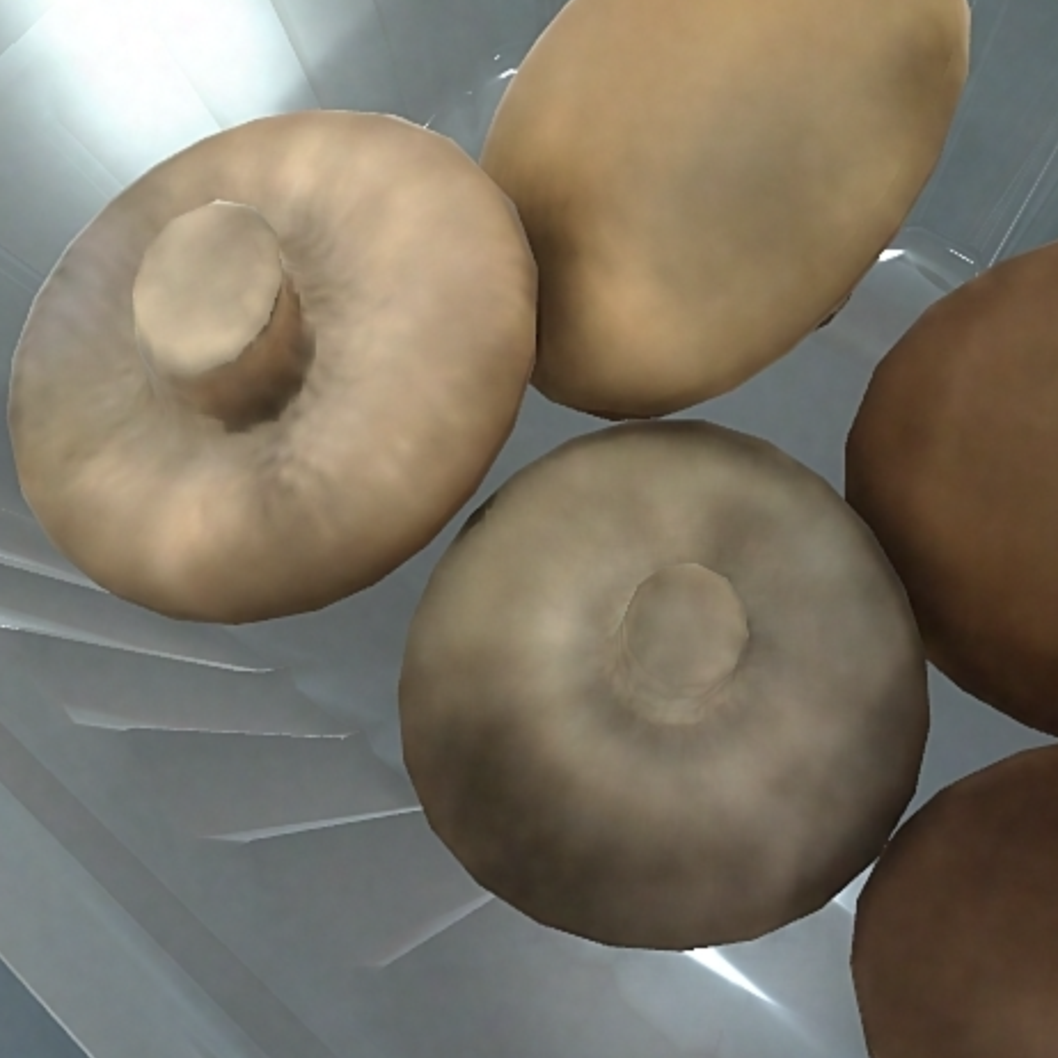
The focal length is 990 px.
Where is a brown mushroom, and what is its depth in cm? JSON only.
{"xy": [635, 752], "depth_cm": 7.8}
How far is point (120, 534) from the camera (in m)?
0.081
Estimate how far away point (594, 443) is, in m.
0.085
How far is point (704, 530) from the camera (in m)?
0.081
